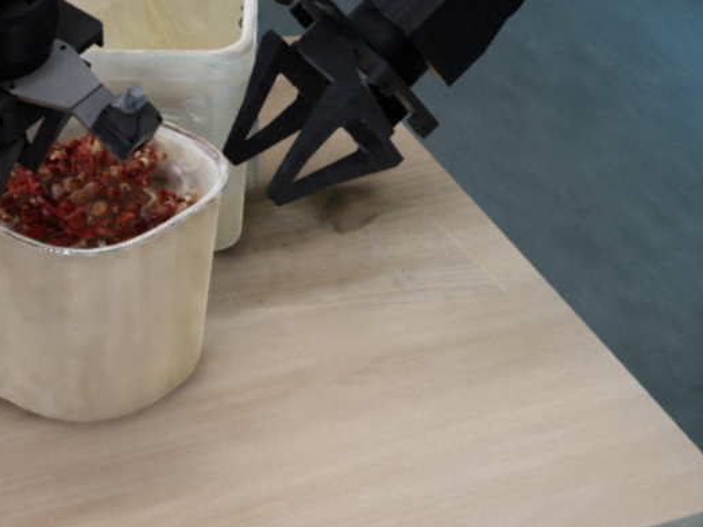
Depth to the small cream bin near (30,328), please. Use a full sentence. Along the camera's viewing axis, the small cream bin near (30,328) is 1.83 m out.
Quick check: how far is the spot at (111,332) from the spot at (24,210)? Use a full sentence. A string stretched from the spot at (111,332) to the spot at (24,210) would measure 0.09 m.
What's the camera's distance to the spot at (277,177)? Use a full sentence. The spot at (277,177) appears at a camera distance of 1.87 m.
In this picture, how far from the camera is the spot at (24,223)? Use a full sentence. The estimated depth of the spot at (24,223) from the camera is 1.83 m.
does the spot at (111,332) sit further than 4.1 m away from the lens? nope
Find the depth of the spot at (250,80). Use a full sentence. The distance between the camera and the spot at (250,80) comes out to 1.91 m.
